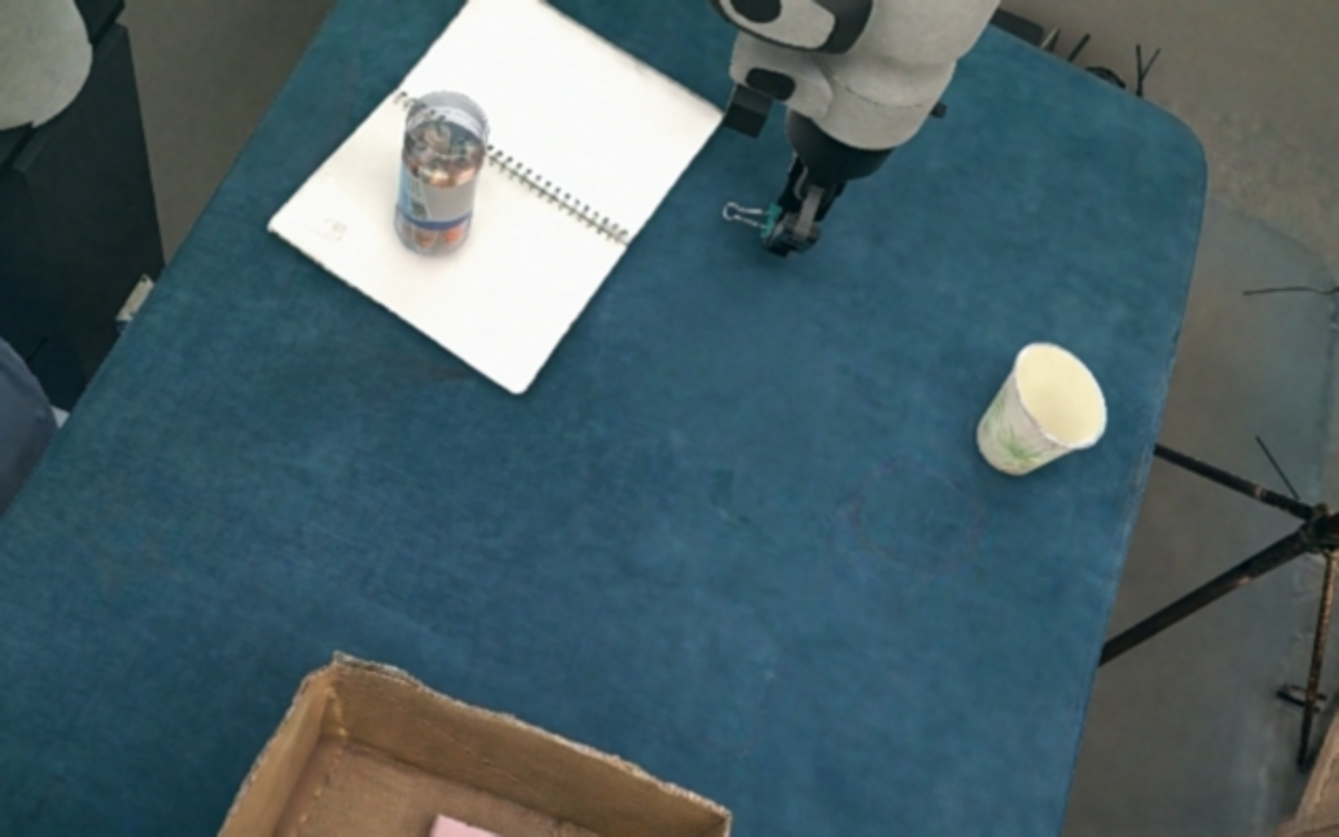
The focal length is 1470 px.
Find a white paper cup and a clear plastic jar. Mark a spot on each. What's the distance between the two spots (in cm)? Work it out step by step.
White paper cup: at (1068, 419), depth ≈ 106.0 cm
Clear plastic jar: at (446, 224), depth ≈ 98.7 cm
Difference across the image ≈ 45.6 cm
Depth difference = 106.0 − 98.7 = 7.3 cm
Distance = √(difference across the image² + depth difference²) = √(45.6² + 7.3²) = 46.2 cm
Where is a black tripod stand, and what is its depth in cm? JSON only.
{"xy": [1296, 545], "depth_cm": 153.0}
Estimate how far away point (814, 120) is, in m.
0.927
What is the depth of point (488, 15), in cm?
113.0
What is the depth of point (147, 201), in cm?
125.3
